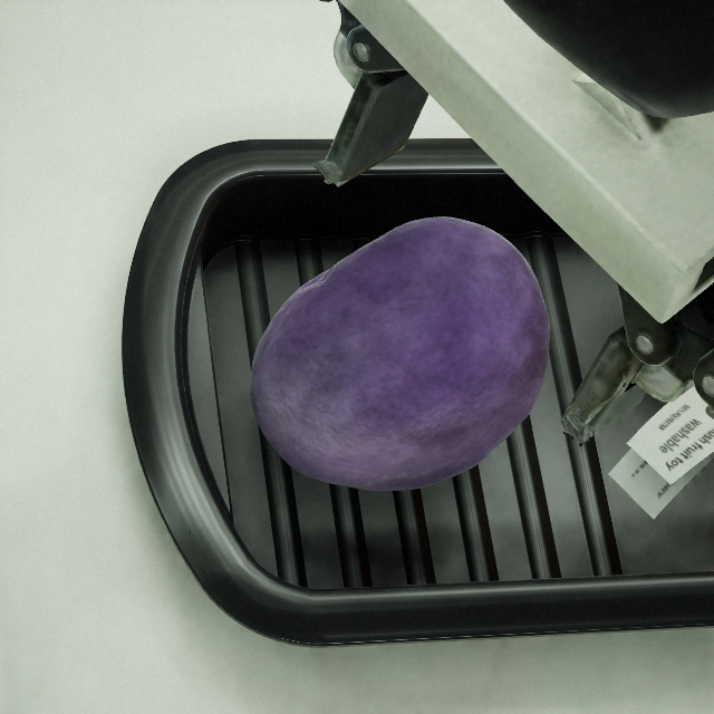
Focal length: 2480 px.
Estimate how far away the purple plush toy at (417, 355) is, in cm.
63.4
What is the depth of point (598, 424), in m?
0.585
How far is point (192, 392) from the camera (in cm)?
65.0
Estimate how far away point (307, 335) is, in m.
0.620
